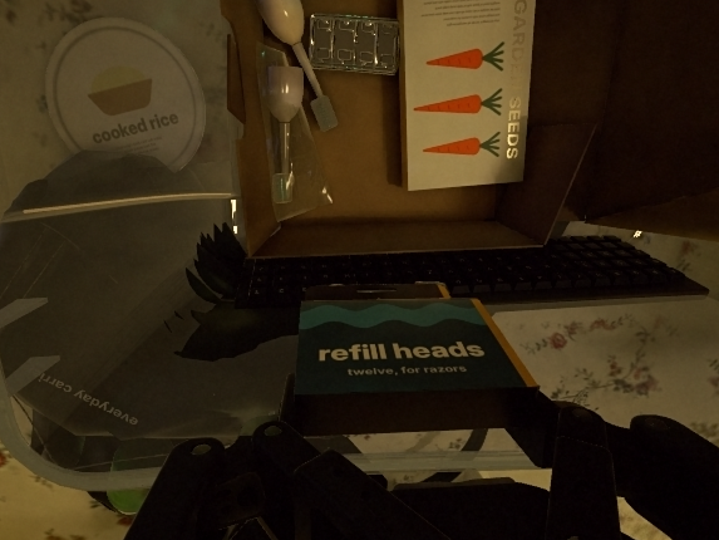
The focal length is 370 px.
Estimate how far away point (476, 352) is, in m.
0.139
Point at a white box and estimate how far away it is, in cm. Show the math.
Pixel: (469, 40)
Opposite edges: (399, 66), (530, 66)
Apparent size = 530 - 399 = 131 px
Physical size ≈ 11.4 cm
Distance from the camera = focal length × physical size / apparent size = 370 × 11.4 / 131 = 32.2 cm
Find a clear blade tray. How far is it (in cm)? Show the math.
Pixel: (340, 33)
Opposite edges: (310, 41), (400, 47)
Apparent size = √((400 - 310)² + (47 - 41)²) = 90 px
Physical size ≈ 8.0 cm
Distance from the camera = focal length × physical size / apparent size = 370 × 8.0 / 90 = 32.9 cm
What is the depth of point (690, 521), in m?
0.101
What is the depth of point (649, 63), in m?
0.312
